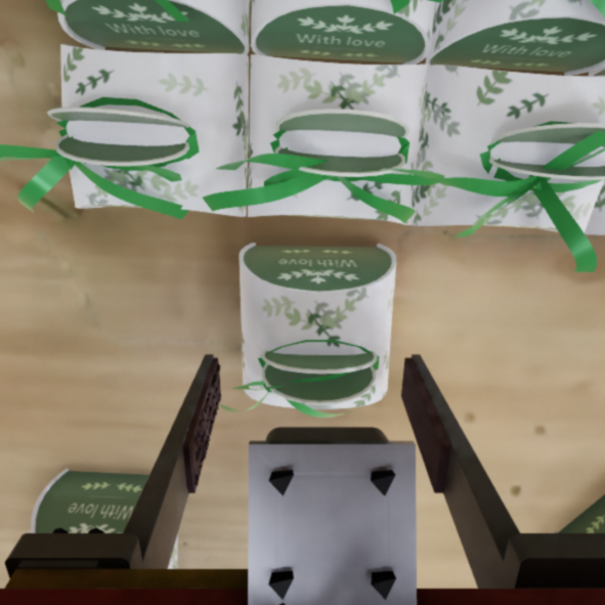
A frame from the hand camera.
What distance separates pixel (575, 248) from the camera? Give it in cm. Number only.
15.8
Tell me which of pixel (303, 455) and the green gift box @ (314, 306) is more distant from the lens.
green gift box @ (314, 306)
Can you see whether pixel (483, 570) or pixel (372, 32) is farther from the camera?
pixel (372, 32)
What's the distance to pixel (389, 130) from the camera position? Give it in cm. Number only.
15.5
